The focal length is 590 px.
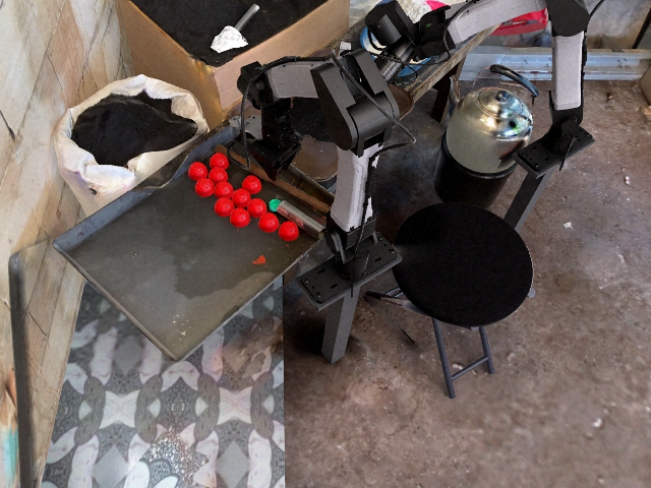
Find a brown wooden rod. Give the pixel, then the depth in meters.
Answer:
(303, 199), 1.257 meters

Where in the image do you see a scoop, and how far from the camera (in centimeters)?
[236, 41], 137.5 centimeters

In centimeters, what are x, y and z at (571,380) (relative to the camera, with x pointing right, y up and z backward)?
(63.0, -35.1, -152.1)

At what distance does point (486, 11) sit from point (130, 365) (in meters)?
1.076

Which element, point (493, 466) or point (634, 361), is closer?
point (493, 466)

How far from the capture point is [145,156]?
1.332 meters

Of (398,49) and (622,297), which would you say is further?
(622,297)

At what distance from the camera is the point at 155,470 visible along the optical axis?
4.081 feet

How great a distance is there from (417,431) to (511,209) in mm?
642

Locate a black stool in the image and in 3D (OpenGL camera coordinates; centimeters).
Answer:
[449, 263], at (25.9, -4.2, -124.3)

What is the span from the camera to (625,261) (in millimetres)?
1727

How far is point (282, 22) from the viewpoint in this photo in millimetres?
1464

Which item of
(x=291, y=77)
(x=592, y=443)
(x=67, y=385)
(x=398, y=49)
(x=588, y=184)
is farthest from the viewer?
(x=588, y=184)

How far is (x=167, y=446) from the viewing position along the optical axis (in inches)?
50.13

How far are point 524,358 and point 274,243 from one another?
77.4 cm

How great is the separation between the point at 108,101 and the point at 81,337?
1.848ft

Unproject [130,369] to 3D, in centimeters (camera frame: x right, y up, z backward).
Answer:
(-45.1, -29.1, -137.2)

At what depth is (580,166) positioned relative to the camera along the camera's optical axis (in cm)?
192.6

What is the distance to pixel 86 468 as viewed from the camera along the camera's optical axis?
123.9cm

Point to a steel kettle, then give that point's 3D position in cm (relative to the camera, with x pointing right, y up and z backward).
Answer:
[491,121], at (43.3, 31.9, -154.3)

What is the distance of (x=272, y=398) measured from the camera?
4.428ft
